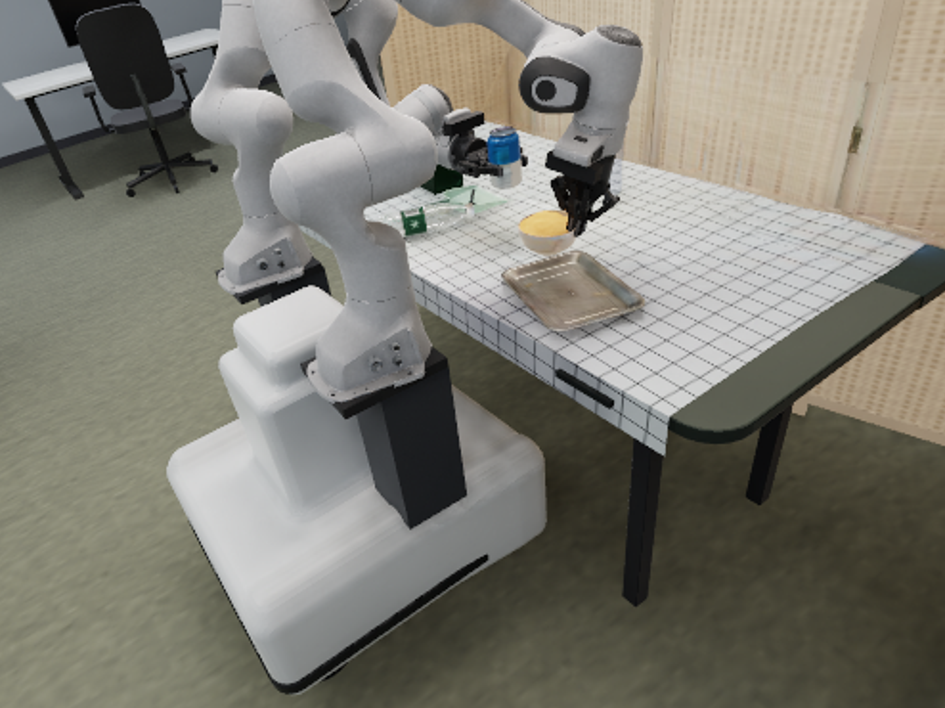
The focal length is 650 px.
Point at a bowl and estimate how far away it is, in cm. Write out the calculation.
Pixel: (532, 232)
Opposite edges: (518, 233), (573, 233)
Size in pixels = 573 − 518 = 55 px
True size ≈ 10.1 cm
Depth = focal length × true size ÷ size in pixels = 650 × 10.1 ÷ 55 = 119.4 cm
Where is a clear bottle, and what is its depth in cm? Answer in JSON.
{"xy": [435, 221], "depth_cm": 150.8}
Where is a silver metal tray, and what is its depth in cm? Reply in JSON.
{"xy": [593, 293], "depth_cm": 120.9}
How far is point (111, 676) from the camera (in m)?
1.551
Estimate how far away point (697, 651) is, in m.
1.368
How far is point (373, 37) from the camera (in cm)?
133.4
